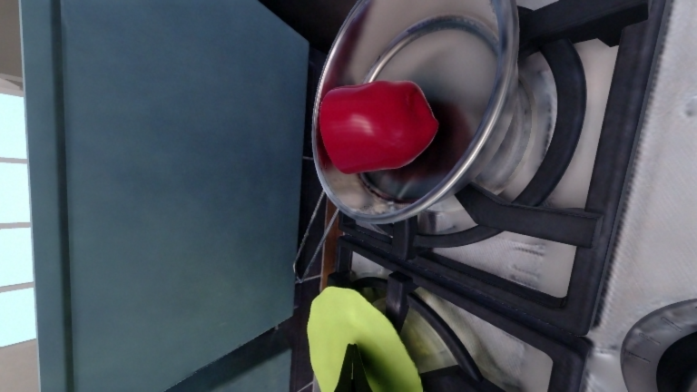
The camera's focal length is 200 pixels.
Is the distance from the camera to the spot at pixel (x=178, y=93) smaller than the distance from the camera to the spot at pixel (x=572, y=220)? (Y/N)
N
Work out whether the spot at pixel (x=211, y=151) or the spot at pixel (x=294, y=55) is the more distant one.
The spot at pixel (x=294, y=55)
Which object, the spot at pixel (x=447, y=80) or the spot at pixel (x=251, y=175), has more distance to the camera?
The spot at pixel (x=251, y=175)
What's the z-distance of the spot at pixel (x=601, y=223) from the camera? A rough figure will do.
About 0.06 m
